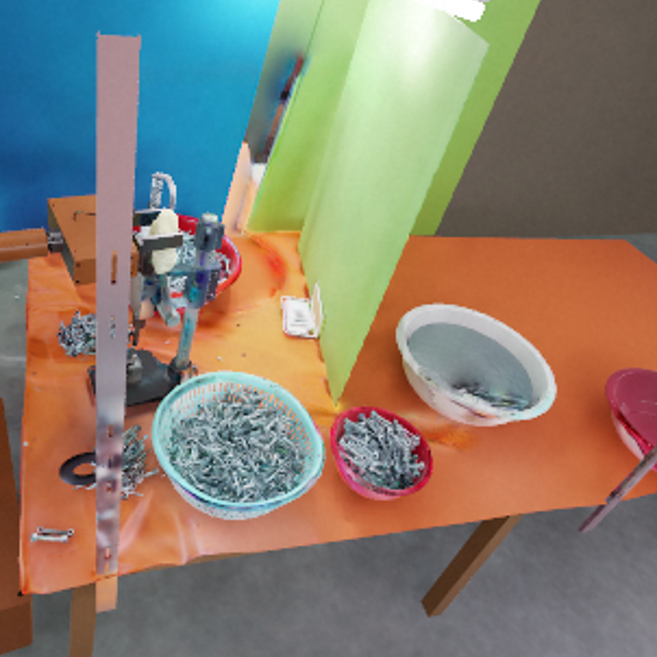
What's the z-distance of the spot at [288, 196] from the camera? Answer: About 5.5 feet.
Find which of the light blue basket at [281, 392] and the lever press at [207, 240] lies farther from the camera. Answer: The light blue basket is more distant.
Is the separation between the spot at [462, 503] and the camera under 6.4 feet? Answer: Yes
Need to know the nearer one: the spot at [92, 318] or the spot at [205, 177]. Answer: Looks like the spot at [92, 318].
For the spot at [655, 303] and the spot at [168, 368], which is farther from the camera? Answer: That would be the spot at [655, 303].
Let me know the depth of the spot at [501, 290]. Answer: The spot at [501, 290] sits about 6.1 feet away.
